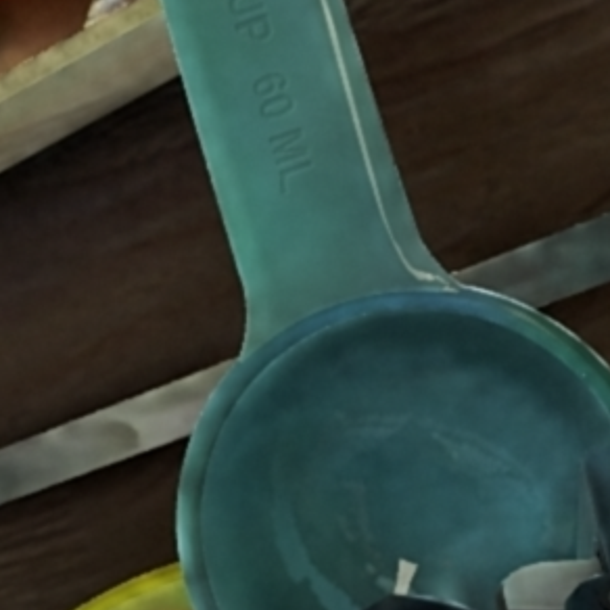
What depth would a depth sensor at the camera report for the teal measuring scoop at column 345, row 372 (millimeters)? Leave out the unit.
191
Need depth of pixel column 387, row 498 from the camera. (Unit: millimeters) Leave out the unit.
197
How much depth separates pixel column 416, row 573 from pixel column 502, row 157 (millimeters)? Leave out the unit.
101
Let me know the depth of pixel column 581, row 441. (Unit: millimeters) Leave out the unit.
185
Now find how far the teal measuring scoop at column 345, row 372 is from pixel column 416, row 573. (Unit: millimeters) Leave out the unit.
32
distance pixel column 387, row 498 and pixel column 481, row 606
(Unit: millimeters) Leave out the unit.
21
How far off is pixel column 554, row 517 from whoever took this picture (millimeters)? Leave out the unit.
190
